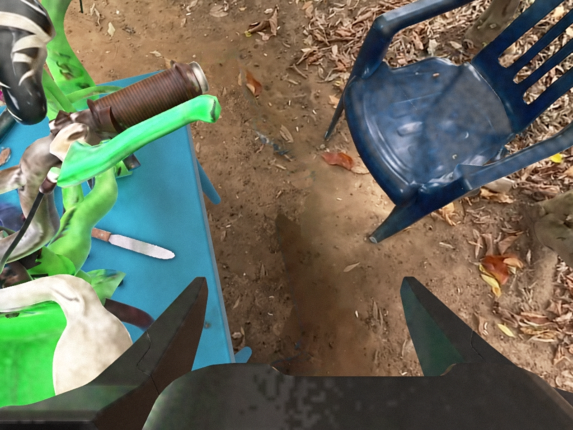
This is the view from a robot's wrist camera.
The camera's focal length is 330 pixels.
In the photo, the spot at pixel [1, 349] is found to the left of the gripper.
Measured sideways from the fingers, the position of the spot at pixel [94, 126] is 5in to the left.
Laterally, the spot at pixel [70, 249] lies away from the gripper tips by 10in to the left.
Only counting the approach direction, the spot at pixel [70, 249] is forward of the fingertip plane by 7in.
